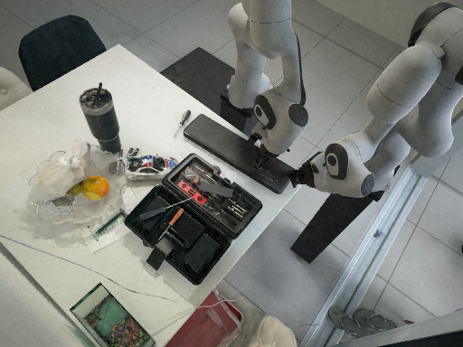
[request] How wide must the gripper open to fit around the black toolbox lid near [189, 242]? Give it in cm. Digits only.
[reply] 22.1
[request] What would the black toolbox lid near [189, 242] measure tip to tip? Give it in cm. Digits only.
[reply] 32.1
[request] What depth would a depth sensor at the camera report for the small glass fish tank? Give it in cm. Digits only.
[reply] 99.8
